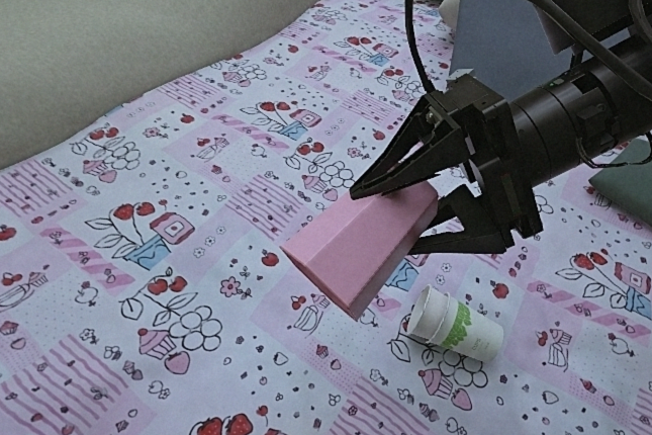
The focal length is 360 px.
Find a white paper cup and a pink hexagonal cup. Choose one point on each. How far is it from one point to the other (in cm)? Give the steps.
White paper cup: pixel (431, 321), depth: about 45.2 cm
Pink hexagonal cup: pixel (353, 259), depth: about 21.5 cm
Gap across the image: about 13.4 cm
Depth gap = 45.2 - 21.5 = 23.7 cm
Distance = sqrt(gap across the image^2 + depth gap^2) = sqrt(13.4^2 + 23.7^2) = 27.2 cm
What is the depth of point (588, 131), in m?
0.20
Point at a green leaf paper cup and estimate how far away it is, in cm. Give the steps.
Pixel: (480, 343)
Opposite edges: (441, 319), (501, 345)
Size in the image = sqrt((501 - 441)^2 + (345 - 319)^2) = 65 px
Actual size: about 8.4 cm
Depth = focal length * actual size / size in the image = 360 * 8.4 / 65 = 46.5 cm
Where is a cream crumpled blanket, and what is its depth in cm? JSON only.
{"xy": [45, 38], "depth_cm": 63.6}
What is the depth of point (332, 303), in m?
0.51
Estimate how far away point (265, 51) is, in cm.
86.8
